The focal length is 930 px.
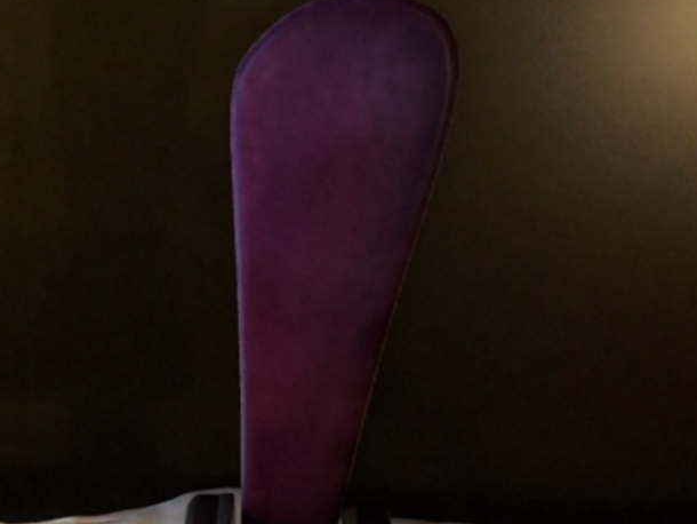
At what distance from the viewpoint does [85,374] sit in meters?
0.178

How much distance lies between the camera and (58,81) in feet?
0.508

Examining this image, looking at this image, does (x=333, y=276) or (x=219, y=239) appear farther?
(x=219, y=239)

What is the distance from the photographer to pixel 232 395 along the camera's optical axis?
0.183 meters

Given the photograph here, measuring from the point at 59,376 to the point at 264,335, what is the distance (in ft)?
0.257

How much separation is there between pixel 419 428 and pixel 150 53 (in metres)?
0.091

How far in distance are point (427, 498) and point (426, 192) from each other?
104 mm

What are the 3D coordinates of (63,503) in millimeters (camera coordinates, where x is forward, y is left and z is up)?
(190, 59, -50)

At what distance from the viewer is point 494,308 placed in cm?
18.0

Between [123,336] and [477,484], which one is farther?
[477,484]

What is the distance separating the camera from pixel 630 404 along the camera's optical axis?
191 mm

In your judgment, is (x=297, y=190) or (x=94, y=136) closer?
(x=297, y=190)

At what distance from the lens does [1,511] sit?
18.9 cm

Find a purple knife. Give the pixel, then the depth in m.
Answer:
(307, 278), 0.113 m

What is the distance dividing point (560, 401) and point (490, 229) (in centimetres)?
4.1

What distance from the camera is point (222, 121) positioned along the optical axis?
6.31 inches

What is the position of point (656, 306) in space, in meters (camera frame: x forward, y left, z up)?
(0.182, -0.059, -0.008)

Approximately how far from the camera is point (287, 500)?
0.125 m
